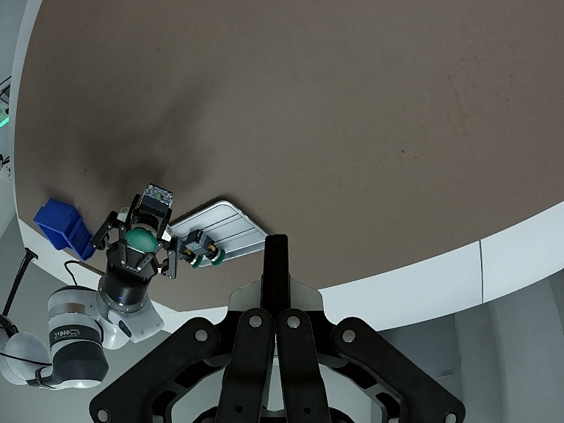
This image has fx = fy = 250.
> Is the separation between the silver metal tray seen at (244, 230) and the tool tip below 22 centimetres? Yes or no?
No.
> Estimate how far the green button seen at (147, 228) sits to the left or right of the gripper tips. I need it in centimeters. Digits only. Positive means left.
+14.7
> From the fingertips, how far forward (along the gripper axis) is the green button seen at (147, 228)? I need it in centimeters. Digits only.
9.6
